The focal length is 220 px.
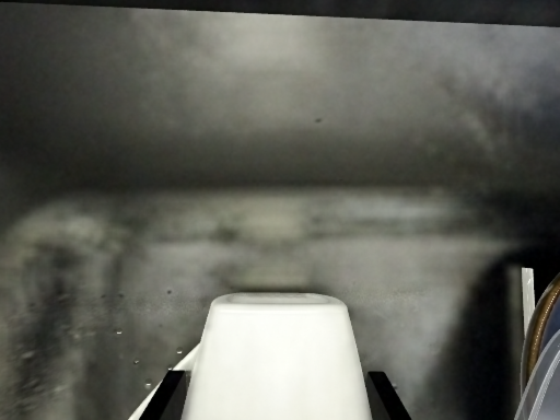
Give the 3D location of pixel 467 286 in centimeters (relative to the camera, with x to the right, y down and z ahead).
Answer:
(14.2, 5.7, 16.3)

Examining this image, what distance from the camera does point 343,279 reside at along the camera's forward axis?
15.7 cm

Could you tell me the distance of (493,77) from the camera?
5.5cm

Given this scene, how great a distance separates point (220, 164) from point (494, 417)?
24.8 centimetres

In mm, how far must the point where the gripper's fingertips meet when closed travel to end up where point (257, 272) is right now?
62

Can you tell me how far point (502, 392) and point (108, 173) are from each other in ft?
0.95

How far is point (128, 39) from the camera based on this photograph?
43mm

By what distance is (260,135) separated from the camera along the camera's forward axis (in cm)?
7.9

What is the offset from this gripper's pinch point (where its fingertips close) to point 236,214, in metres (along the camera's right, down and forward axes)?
(-0.029, -0.075, 0.047)

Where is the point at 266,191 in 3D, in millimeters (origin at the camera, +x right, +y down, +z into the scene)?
(-9, -12, 141)

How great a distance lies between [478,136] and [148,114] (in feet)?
0.39

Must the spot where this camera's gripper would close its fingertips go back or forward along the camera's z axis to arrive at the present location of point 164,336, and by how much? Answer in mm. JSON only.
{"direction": "forward", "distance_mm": 39}

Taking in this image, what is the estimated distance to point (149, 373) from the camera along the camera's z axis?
138 mm

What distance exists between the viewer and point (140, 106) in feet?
0.20

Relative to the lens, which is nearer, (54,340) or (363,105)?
(363,105)

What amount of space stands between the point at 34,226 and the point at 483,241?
1.003 feet

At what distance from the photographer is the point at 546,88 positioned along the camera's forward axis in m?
0.06

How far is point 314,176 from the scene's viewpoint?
0.12m

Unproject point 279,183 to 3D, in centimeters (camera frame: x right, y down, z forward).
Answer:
(0.0, -1.6, 13.1)

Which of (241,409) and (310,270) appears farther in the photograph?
(310,270)

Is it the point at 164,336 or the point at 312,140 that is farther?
the point at 164,336

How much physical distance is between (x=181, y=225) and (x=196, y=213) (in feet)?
0.05

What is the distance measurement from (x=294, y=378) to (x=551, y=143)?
14.0 centimetres

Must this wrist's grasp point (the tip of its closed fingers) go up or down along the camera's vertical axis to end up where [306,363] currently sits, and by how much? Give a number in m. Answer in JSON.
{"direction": "up", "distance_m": 0.025}

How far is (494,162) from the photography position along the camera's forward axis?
109 mm
